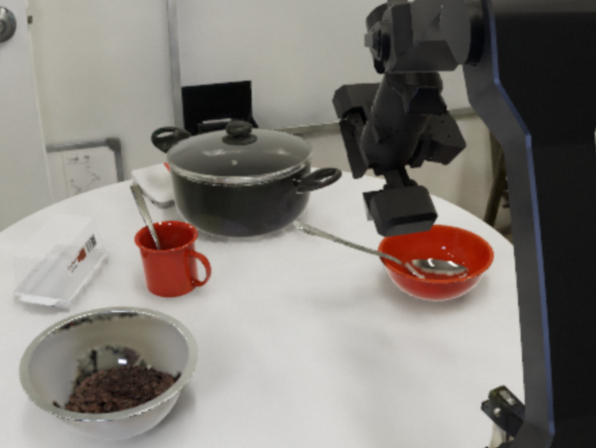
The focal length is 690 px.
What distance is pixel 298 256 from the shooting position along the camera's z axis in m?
1.064

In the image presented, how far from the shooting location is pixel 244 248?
109.1cm

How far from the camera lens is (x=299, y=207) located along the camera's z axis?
113.1 centimetres

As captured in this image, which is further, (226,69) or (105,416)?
(226,69)

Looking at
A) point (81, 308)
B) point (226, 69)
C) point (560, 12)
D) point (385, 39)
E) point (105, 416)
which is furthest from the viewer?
point (226, 69)

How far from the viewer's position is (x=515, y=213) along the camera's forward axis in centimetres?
33.6

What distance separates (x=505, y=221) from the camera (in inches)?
97.12

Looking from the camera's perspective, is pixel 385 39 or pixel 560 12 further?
pixel 385 39

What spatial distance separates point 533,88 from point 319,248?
785mm

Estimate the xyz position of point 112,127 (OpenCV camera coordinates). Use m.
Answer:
(-0.540, -0.270, 1.925)

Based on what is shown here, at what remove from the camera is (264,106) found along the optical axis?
6.600ft

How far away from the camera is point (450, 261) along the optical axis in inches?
39.79

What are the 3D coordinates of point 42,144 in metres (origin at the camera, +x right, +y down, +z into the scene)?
(-0.666, -0.191, 1.692)

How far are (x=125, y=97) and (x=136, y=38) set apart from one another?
0.571 ft

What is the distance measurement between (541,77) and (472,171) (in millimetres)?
2080

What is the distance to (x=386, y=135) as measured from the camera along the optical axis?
0.655 m

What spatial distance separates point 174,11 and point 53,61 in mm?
370
